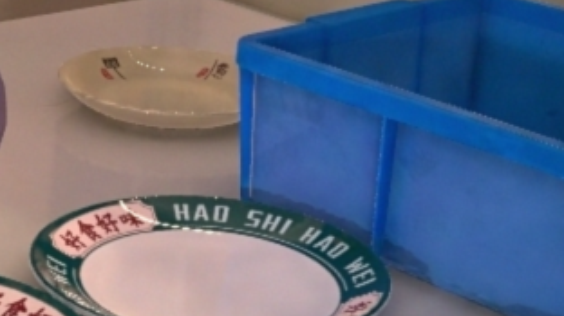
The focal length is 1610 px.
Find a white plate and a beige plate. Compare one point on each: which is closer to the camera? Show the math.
White plate: at (138, 271), depth ≈ 82.7 cm
Beige plate: at (140, 83), depth ≈ 112.8 cm
Comparison: 82.7 < 112.8
Answer: white plate
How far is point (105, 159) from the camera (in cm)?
100.1
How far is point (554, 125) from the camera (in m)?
1.016
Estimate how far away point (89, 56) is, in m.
1.133
